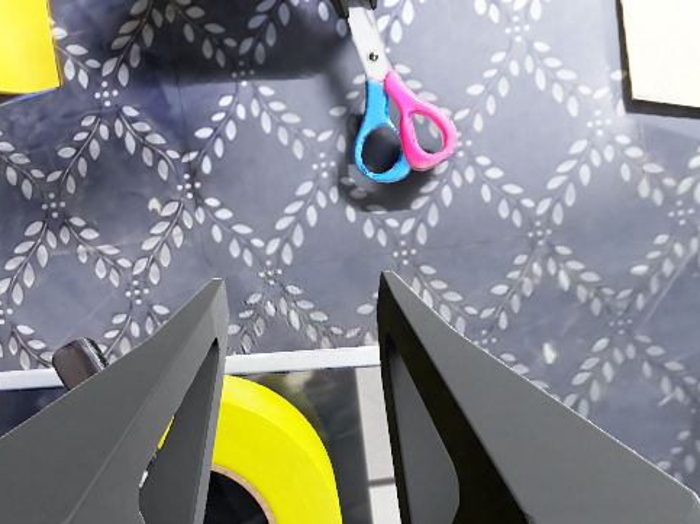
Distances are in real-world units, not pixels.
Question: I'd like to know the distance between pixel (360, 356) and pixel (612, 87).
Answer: Between pixel (360, 356) and pixel (612, 87), the distance is 8.8 in.

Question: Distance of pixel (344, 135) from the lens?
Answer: Relative to the camera, pixel (344, 135) sits at a depth of 11.8 in.

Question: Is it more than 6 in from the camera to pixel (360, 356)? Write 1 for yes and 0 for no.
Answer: 1

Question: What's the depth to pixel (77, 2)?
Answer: The estimated depth of pixel (77, 2) from the camera is 11.1 in.

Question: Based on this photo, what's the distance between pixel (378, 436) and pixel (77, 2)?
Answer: Pixel (77, 2) lies at a distance from pixel (378, 436) of about 12.2 in.

